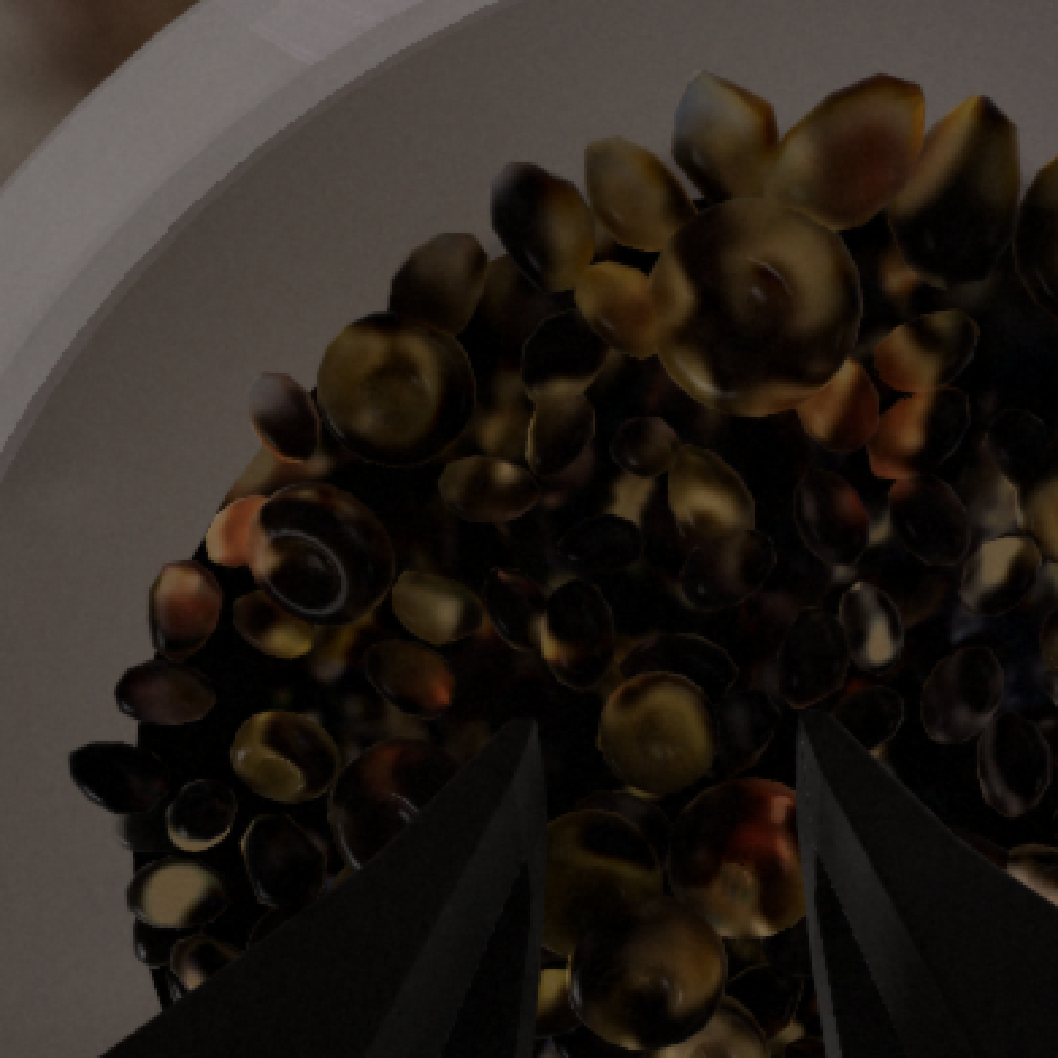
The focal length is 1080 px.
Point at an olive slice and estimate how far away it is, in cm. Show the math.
Location: (737, 848)
Edge pixels: (725, 779), (741, 938)
Apparent span = sqrt((741 - 725)^2 + (938 - 779)^2) = 160 px
Actual span: about 1.7 cm
Depth = focal length * actual span / apparent span = 1080 * 1.7 / 160 = 11.5 cm
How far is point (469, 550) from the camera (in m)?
0.138
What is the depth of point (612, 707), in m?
0.118
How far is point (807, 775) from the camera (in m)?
0.105
